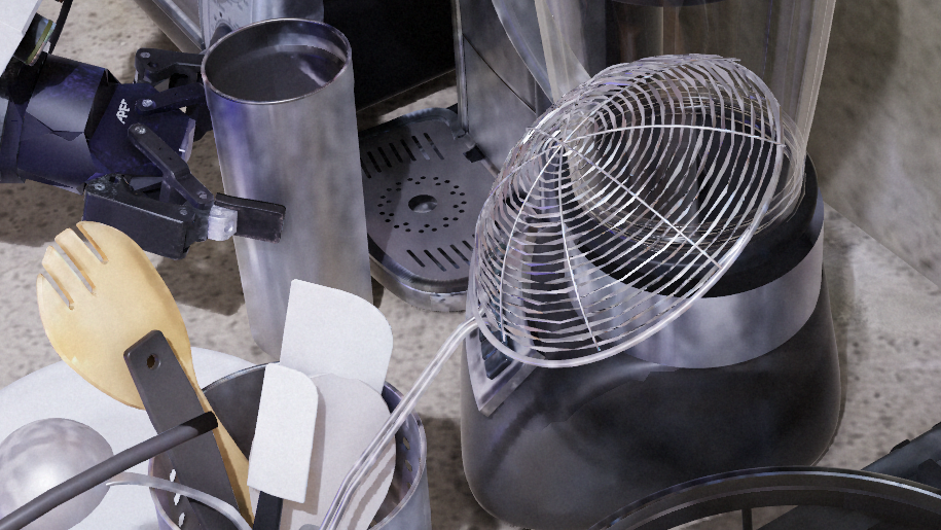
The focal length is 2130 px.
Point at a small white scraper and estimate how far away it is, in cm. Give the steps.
Location: (290, 475)
Edges: (252, 445), (311, 453)
Apparent span = sqrt((311 - 252)^2 + (453 - 445)^2) = 60 px
Actual span: about 2.8 cm
Distance = focal length * actual span / apparent span = 2130 * 2.8 / 60 = 99.4 cm
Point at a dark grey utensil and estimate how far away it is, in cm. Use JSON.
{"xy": [163, 411], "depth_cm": 90.3}
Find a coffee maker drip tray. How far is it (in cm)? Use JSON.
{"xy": [389, 237], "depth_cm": 127.2}
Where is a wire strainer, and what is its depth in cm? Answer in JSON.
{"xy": [569, 99], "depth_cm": 89.1}
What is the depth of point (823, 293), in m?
1.09
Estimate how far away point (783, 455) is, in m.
1.10
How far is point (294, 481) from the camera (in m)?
0.94
